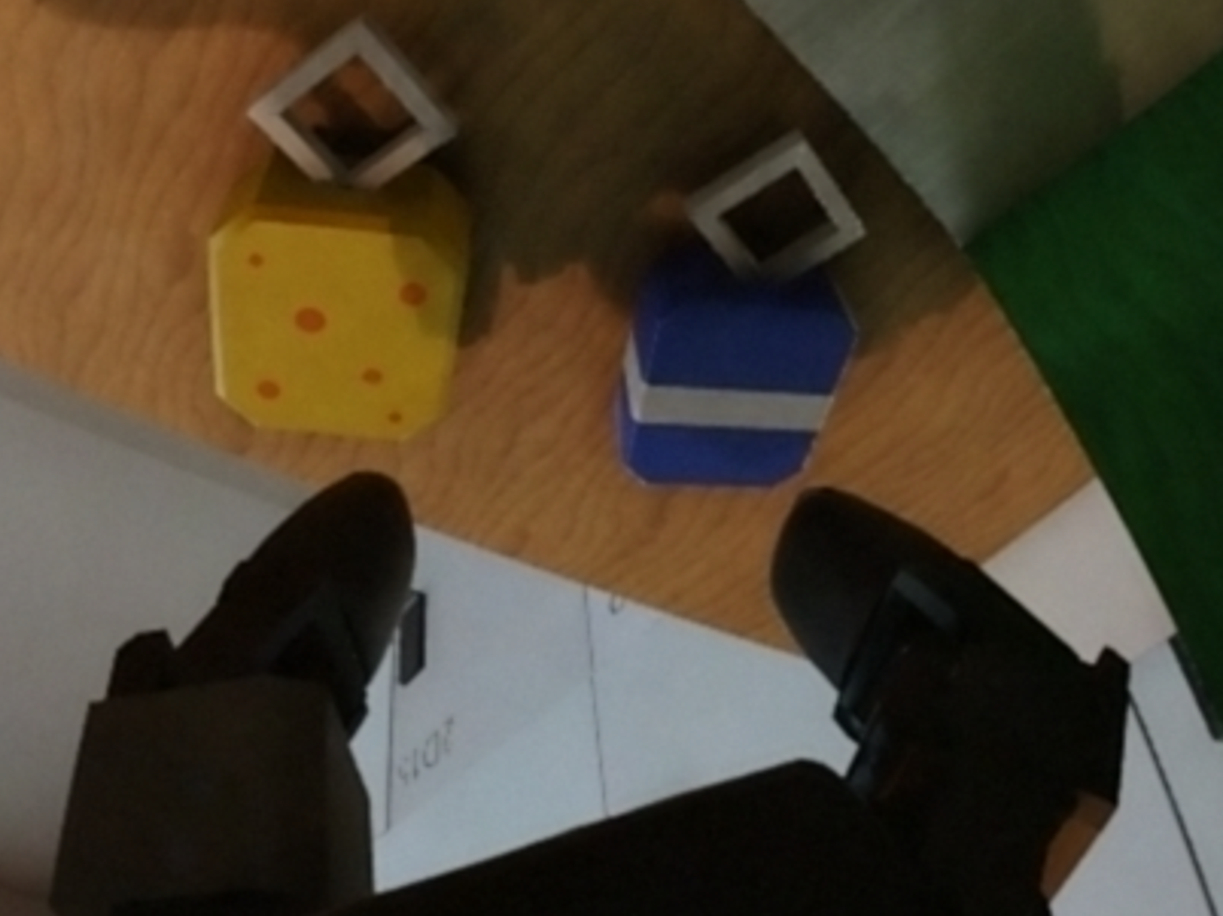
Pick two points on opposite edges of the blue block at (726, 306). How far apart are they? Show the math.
Actual size ≈ 4.4 cm
Edges: (639, 288), (857, 335)
Size in the image = sqrt((857 - 639)^2 + (335 - 288)^2) = 223 px
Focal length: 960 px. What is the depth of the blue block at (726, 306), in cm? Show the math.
Depth = focal length * actual size / size in the image = 960 * 4.4 / 223 = 18.9 cm
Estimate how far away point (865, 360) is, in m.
0.217
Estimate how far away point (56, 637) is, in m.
1.549
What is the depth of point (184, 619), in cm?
153.3
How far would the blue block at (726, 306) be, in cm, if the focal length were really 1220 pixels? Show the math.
Depth = focal length * actual size / size in the image = 1220 * 4.4 / 223 = 24.1 cm
